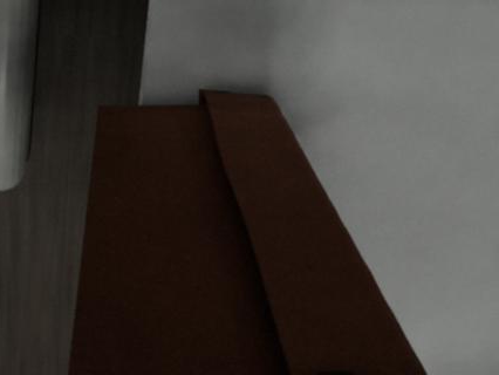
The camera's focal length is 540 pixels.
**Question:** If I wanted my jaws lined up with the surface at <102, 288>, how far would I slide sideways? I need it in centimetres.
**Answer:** Left: 9.1 centimetres

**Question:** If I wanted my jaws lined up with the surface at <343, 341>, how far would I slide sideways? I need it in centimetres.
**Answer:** Right: 1.6 centimetres

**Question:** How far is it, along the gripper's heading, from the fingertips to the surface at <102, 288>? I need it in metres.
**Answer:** 0.076 metres

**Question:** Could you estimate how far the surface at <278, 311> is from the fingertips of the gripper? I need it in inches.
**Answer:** 2.1 inches

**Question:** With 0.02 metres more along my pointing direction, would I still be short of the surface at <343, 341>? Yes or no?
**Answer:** Yes

